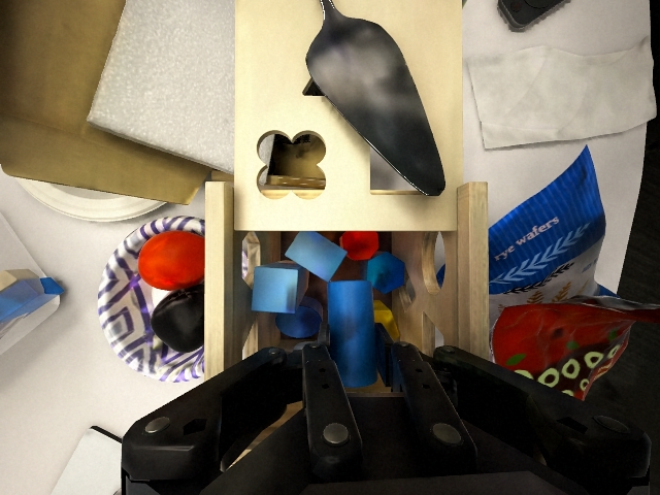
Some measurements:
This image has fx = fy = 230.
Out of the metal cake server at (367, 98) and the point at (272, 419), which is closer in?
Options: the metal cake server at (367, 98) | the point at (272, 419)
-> the point at (272, 419)
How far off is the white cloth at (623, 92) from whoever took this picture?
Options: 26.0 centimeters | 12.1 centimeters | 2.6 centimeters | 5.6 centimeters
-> 26.0 centimeters
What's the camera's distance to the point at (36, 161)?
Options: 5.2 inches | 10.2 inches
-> 5.2 inches
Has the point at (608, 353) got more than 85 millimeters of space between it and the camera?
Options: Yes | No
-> Yes
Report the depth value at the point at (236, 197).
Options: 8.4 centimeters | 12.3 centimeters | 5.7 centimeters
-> 12.3 centimeters
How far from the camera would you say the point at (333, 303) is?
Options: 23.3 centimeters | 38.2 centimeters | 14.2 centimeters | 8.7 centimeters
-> 14.2 centimeters
